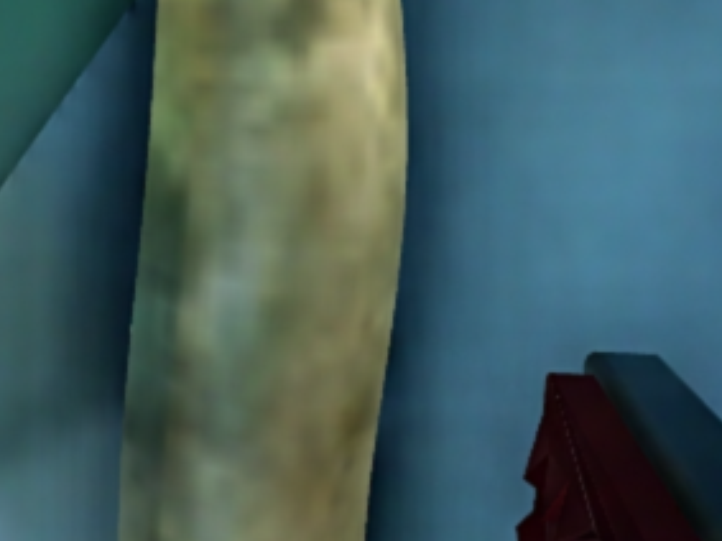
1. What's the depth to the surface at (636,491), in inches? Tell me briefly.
From where the picture was taken, the surface at (636,491) is about 2.5 inches away.
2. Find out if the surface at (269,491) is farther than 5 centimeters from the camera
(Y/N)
Y.
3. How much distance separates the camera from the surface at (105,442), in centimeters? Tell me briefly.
In this image, the depth of the surface at (105,442) is roughly 10.4 centimeters.
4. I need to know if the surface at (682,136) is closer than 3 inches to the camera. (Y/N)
N.
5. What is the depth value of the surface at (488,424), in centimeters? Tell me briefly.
The distance from the camera to the surface at (488,424) is 10.5 centimeters.
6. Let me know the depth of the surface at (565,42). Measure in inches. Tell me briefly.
From the lens, the surface at (565,42) is about 3.9 inches away.
